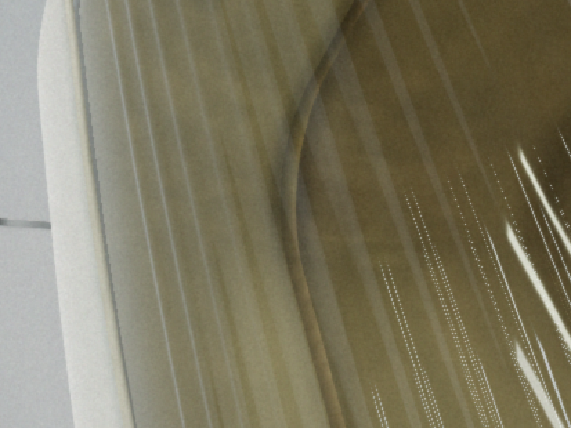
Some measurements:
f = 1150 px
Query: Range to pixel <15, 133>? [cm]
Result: 52.6
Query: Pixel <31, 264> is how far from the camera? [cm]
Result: 53.9
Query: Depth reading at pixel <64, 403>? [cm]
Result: 55.6
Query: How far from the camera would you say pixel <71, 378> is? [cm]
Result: 27.8
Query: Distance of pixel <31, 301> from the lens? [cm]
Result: 54.2
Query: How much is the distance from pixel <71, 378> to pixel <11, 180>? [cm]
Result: 26.6
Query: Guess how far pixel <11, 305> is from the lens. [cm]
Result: 53.8
